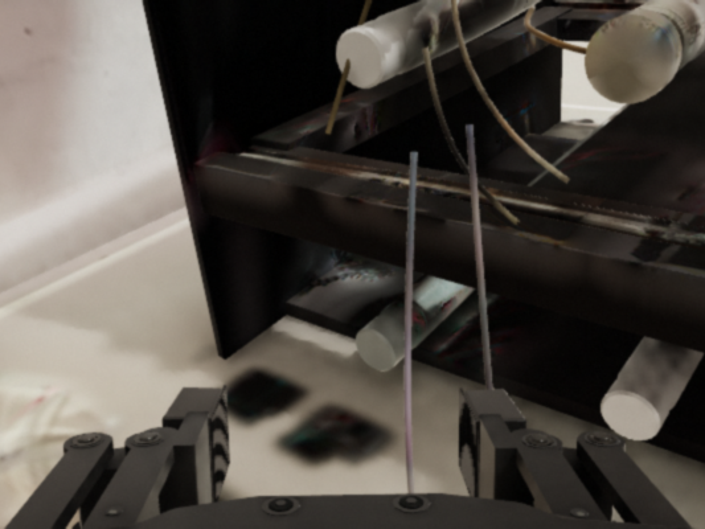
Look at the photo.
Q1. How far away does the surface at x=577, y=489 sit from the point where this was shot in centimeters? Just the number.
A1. 10.6

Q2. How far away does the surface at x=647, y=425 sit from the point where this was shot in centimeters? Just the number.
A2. 30.5

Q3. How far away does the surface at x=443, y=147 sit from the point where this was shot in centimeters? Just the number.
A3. 56.8

